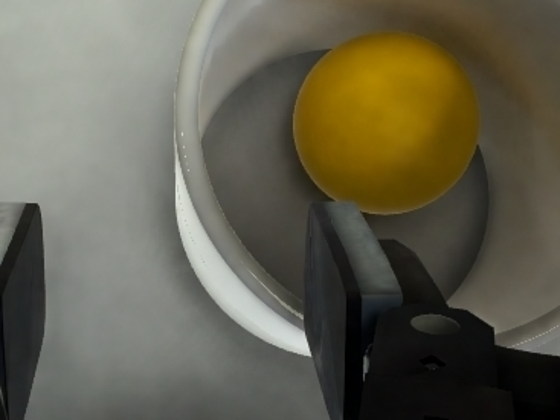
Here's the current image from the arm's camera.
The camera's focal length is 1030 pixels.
range to the spot at pixel x=319, y=272: 14.2 centimeters
Distance (the spot at pixel x=319, y=272, the yellow ball at pixel x=382, y=115): 8.1 centimeters
range to the spot at pixel x=32, y=110: 26.1 centimeters
farther object (the yellow ball at pixel x=382, y=115 | the spot at pixel x=331, y=257): the yellow ball at pixel x=382, y=115
the spot at pixel x=505, y=98 z-depth: 23.7 centimeters
shallower of the spot at pixel x=304, y=211 and the spot at pixel x=359, y=281: the spot at pixel x=359, y=281
viewer distance to the spot at pixel x=202, y=40: 16.8 centimeters
